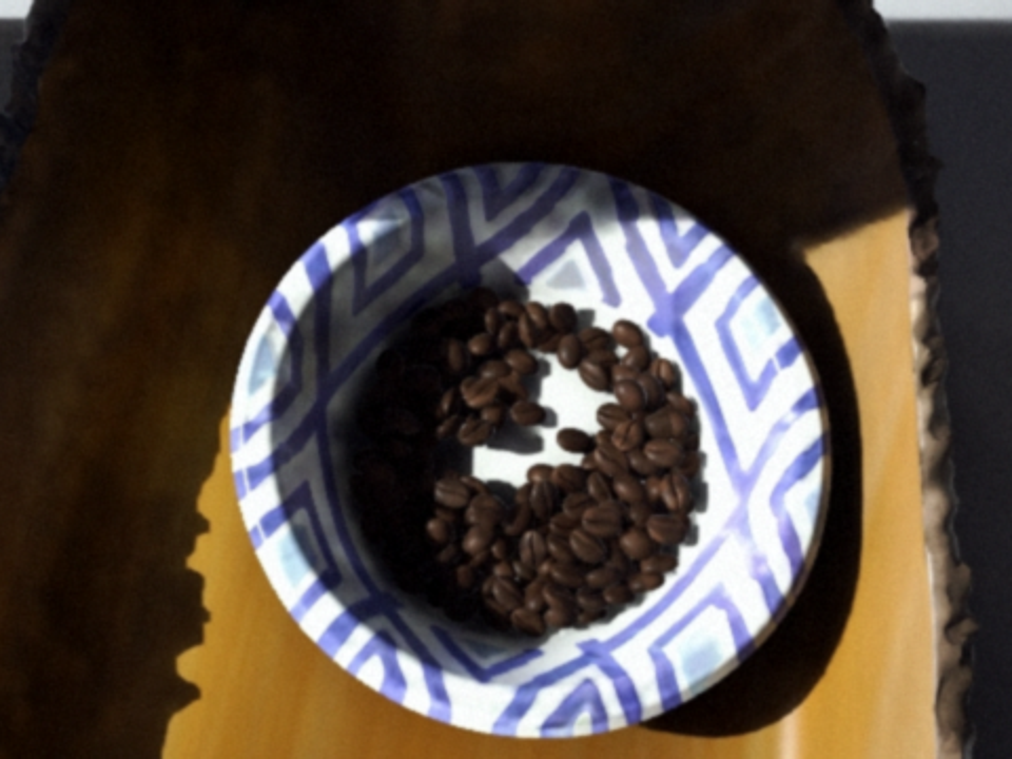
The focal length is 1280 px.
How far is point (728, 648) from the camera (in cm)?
30.7
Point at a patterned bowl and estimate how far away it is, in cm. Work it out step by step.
Position in the image: (456, 251)
Edges: (400, 189), (662, 712)
Span in the image = sqrt((662 - 400)**2 + (712 - 189)**2) = 585 px
True span ~ 14.9 cm
Distance from the camera = focal length * true span / span in the image = 1280 * 14.9 / 585 = 32.6 cm
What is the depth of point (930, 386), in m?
0.33
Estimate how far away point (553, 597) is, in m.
0.33
